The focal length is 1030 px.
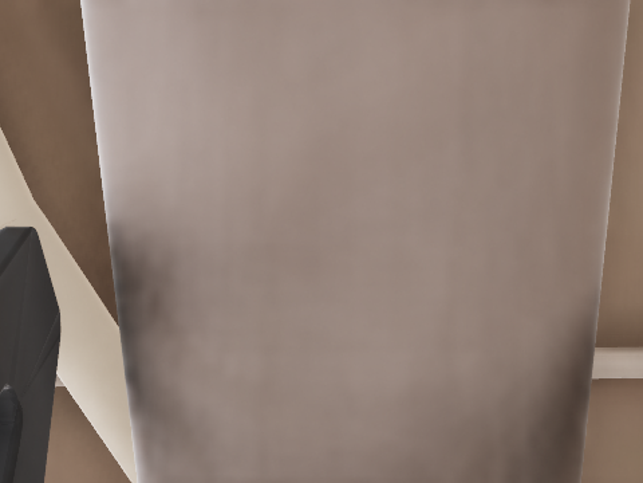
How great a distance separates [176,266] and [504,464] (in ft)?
0.119

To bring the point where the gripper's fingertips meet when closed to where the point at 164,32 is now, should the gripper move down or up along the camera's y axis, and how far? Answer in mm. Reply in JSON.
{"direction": "up", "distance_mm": 20}

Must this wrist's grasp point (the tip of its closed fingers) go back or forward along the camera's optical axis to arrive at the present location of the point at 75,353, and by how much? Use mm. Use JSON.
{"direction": "forward", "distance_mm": 23}

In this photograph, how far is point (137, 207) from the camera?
9.1cm

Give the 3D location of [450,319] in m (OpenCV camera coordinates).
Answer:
(0.011, 0.007, 0.091)

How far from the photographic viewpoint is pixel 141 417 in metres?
0.102

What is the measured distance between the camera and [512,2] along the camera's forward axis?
0.081 meters

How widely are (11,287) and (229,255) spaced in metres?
0.019

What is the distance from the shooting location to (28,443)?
0.310 ft

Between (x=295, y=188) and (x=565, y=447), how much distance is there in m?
0.039

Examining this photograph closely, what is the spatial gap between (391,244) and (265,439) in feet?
0.075

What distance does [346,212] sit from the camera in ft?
0.287

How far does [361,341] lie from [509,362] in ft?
0.045

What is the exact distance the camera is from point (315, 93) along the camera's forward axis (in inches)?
3.28

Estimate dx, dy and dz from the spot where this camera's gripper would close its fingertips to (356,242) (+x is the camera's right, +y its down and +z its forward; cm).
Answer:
(-0.1, -0.3, -1.3)

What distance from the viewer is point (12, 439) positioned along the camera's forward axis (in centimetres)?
9.2

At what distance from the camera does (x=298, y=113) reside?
0.084 meters

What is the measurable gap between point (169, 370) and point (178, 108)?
2.6 cm

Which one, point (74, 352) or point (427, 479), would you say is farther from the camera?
point (74, 352)

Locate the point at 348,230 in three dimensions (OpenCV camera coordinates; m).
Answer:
(0.002, -0.001, 0.088)

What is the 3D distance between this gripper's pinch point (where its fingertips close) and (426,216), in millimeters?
15

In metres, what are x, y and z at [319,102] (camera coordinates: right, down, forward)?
(0.000, -0.011, 0.084)

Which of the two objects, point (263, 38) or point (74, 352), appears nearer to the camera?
point (263, 38)

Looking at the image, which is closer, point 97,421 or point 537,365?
point 537,365

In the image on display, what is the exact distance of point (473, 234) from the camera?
8.8 centimetres
